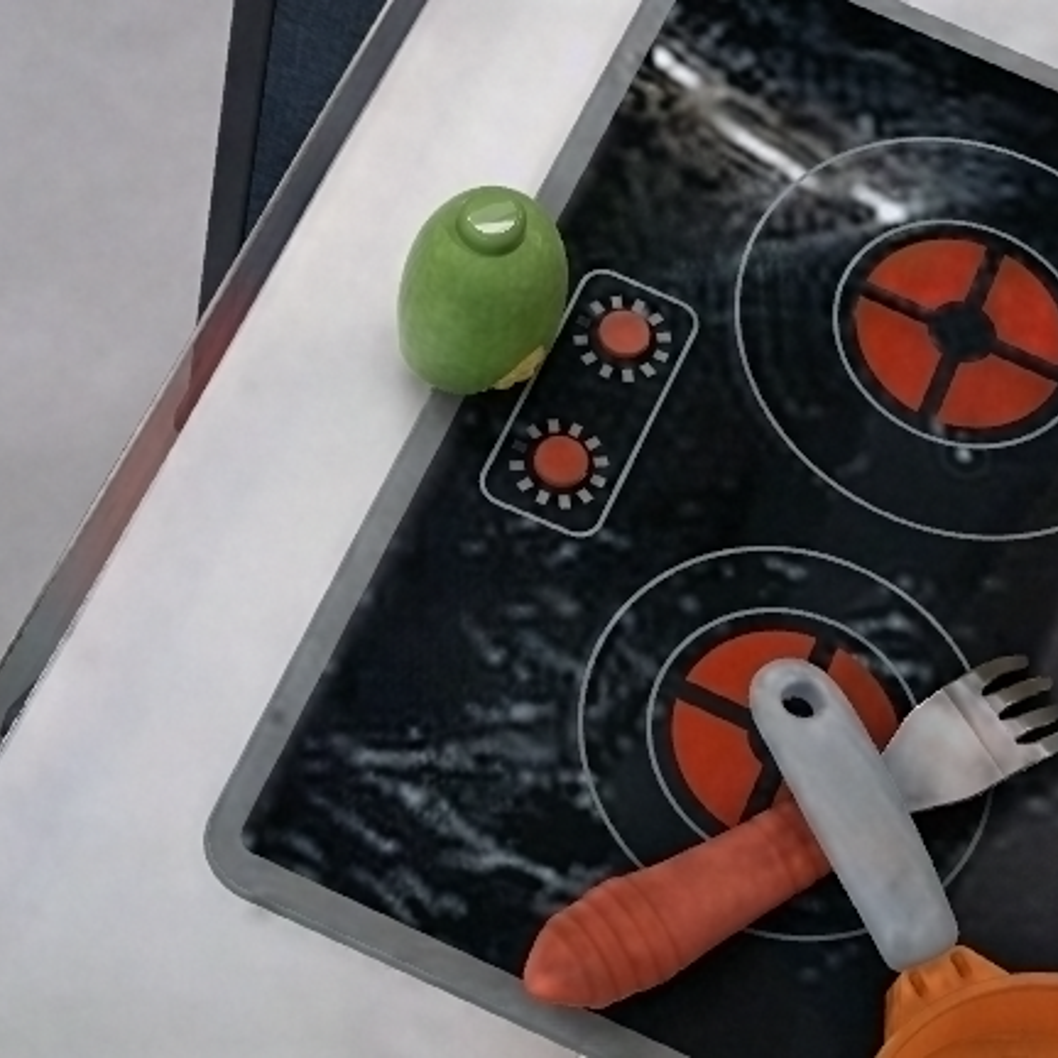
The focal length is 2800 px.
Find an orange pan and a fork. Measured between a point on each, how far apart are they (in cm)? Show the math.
Orange pan: pixel (846, 784), depth ≈ 55.2 cm
Fork: pixel (672, 895), depth ≈ 55.7 cm
Difference across the image ≈ 4.1 cm
Depth difference = 55.7 − 55.2 = 0.5 cm
Distance = √(difference across the image² + depth difference²) = √(4.1² + 0.5²) = 4.1 cm
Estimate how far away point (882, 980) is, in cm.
57.1
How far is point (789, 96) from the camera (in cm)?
66.6
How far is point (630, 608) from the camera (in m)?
0.600
